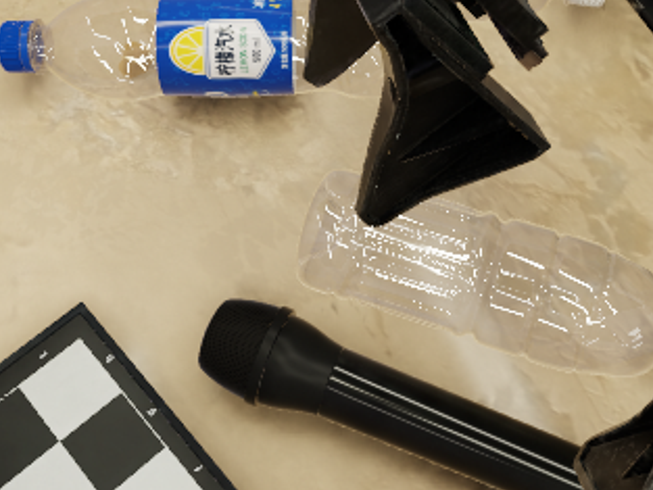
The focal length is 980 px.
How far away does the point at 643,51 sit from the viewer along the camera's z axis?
58.7 centimetres

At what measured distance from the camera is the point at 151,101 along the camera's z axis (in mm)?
575

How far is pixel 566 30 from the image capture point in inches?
23.43

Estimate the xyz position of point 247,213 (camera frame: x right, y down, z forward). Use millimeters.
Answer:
(-44, -18, 540)

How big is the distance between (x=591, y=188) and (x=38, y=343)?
1.002 ft

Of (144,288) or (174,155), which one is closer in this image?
(144,288)

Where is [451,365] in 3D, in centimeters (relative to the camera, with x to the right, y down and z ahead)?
(6.3, 6.0, 49.9)

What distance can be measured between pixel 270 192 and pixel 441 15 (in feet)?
0.832

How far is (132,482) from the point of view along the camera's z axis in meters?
0.453

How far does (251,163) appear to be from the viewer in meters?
0.554

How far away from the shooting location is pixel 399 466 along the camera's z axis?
47.7 centimetres

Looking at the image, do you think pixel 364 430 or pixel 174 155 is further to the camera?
pixel 174 155

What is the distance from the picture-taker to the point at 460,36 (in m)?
0.305

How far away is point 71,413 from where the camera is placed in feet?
1.533

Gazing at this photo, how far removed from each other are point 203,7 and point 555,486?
0.994 ft

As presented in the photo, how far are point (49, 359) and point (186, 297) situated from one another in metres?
0.078
